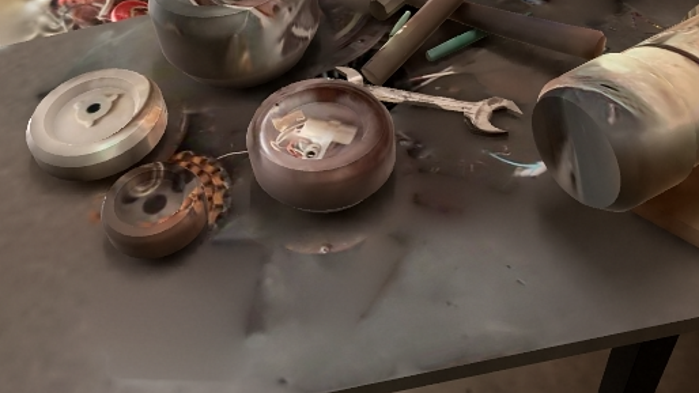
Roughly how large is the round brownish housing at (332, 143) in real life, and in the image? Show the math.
True size ≈ 15.5 cm
Opposite edges: (247, 151), (394, 139)
Apparent size = √((394 − 247)² + (151 − 139)²) = 147 px
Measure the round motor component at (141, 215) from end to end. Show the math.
True size ≈ 11.1 cm
Opposite edges: (107, 233), (202, 186)
Apparent size = √((202 − 107)² + (233 − 186)²) = 106 px
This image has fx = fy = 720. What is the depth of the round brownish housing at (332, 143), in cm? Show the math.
Depth = focal length × true size ÷ apparent size = 720 × 15.5 ÷ 147 = 75.9 cm
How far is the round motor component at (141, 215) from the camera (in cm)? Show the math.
Depth = focal length × true size ÷ apparent size = 720 × 11.1 ÷ 106 = 75.4 cm
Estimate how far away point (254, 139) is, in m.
0.765
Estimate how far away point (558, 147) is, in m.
0.663
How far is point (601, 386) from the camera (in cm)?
88.8
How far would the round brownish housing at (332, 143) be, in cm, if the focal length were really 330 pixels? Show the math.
Depth = focal length × true size ÷ apparent size = 330 × 15.5 ÷ 147 = 34.8 cm
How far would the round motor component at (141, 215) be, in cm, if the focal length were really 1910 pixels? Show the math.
Depth = focal length × true size ÷ apparent size = 1910 × 11.1 ÷ 106 = 200.0 cm
